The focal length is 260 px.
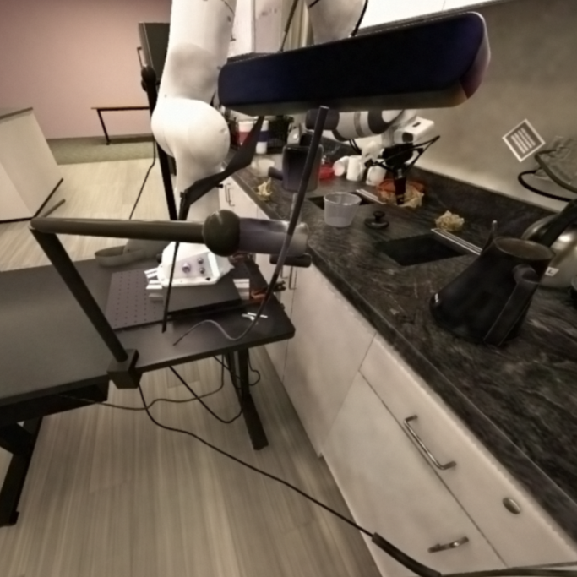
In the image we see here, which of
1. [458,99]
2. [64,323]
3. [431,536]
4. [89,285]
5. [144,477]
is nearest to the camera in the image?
[458,99]

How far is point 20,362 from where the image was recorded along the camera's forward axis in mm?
504

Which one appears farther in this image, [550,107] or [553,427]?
[550,107]

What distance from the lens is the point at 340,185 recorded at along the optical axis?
4.489 ft

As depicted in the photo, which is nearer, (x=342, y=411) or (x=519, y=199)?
(x=342, y=411)

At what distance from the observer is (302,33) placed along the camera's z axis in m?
1.558

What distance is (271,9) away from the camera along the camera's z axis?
1789 mm

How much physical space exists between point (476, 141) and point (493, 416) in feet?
3.139

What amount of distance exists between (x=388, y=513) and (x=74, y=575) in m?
1.072

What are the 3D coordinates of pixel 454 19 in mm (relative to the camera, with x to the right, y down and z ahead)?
(69, -112, 154)

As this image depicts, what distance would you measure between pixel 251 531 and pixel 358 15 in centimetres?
148.8

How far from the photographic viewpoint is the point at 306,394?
3.493 feet

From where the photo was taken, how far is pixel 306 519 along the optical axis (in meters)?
0.846

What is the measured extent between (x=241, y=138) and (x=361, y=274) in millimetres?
1501

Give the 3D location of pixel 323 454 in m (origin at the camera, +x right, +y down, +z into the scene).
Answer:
(0.139, 0.709, 0.967)

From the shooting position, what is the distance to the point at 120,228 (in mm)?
275

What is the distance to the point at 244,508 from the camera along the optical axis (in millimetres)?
845
